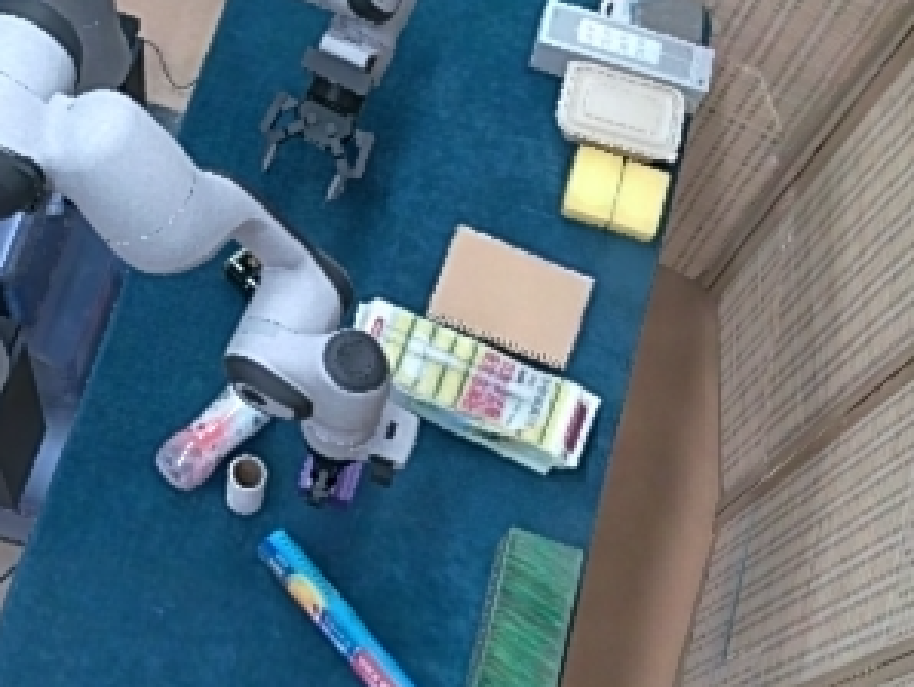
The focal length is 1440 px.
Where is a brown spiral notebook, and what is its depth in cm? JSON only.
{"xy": [516, 292], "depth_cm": 203.4}
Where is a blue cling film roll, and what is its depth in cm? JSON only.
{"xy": [320, 602], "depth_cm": 183.0}
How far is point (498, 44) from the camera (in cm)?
216.6
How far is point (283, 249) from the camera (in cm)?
150.2
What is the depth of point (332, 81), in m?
1.82
